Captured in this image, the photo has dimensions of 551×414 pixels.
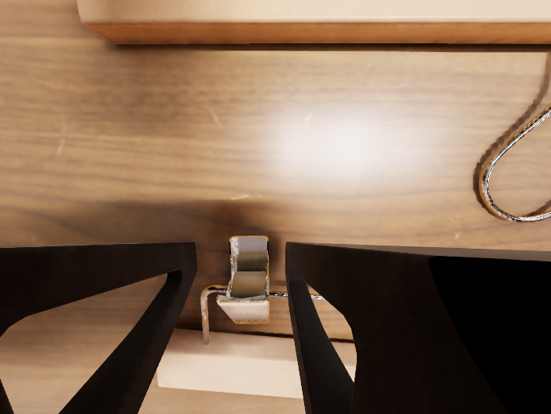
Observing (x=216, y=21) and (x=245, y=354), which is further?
(x=245, y=354)

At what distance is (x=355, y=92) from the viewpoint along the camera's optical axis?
0.081 metres

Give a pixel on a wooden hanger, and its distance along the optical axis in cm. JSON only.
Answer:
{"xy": [202, 365], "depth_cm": 8.9}

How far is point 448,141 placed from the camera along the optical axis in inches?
3.44

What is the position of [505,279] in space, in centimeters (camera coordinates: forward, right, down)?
(2.3, 2.7, 0.9)

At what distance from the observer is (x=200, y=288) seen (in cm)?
9.7

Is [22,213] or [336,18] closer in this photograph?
[336,18]

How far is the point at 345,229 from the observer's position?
0.307ft

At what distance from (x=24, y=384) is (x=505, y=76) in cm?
30.3

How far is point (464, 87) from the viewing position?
0.083 m

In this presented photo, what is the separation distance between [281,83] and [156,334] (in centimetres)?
10.1

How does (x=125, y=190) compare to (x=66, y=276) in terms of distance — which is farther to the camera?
(x=125, y=190)

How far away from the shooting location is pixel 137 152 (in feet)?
0.268

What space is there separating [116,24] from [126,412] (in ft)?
0.376

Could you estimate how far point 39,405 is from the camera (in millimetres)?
109

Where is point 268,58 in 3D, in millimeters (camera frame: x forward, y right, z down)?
(77, -4, -60)

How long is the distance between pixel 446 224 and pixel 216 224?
0.371ft

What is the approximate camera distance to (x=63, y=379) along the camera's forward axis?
10.5 cm
